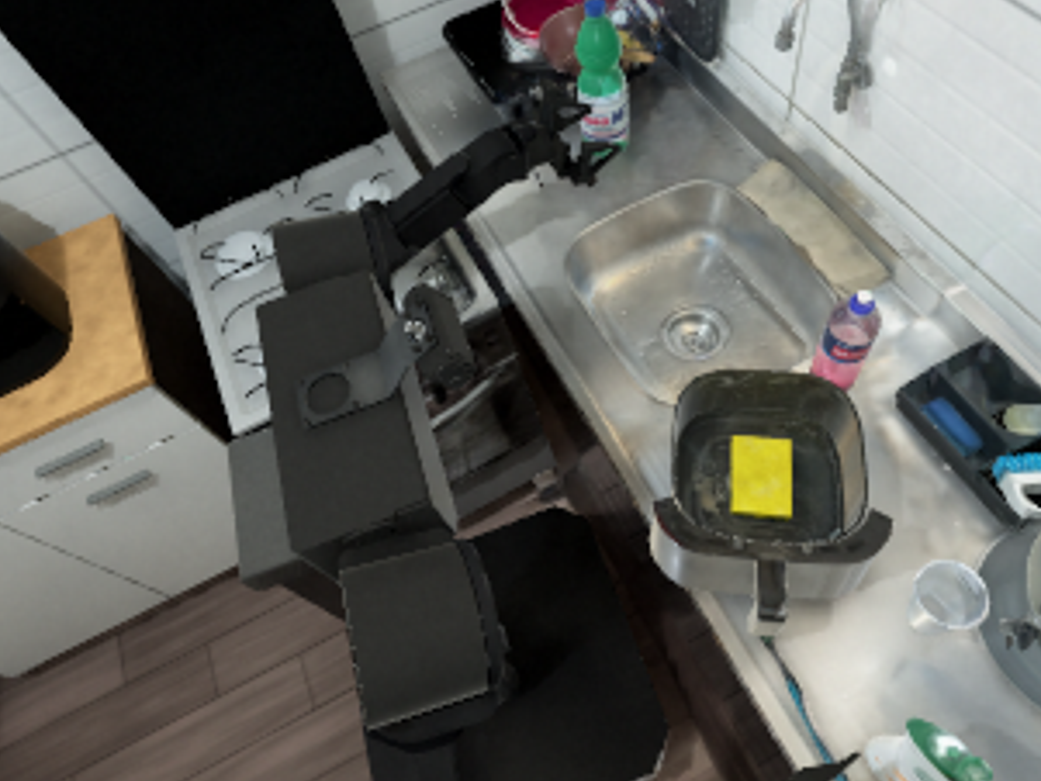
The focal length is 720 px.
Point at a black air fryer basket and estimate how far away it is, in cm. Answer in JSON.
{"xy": [752, 402], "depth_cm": 102.2}
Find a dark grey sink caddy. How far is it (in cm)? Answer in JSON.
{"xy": [977, 368], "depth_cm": 104.5}
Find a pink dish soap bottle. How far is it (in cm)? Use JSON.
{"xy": [838, 357], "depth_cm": 93.1}
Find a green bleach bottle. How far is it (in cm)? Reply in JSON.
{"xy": [600, 32], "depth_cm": 118.2}
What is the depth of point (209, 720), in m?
1.82
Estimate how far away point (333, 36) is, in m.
1.35
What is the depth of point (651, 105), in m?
1.44
